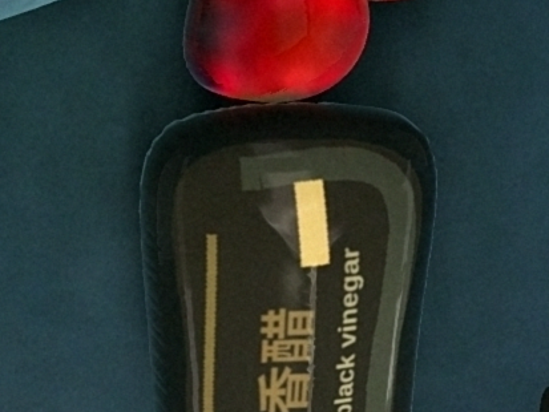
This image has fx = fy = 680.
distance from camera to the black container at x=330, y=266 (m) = 0.117
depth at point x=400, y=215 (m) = 0.117
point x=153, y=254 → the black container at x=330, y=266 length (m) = 0.031
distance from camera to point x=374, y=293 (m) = 0.120
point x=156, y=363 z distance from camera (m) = 0.132
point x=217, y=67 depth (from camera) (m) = 0.110
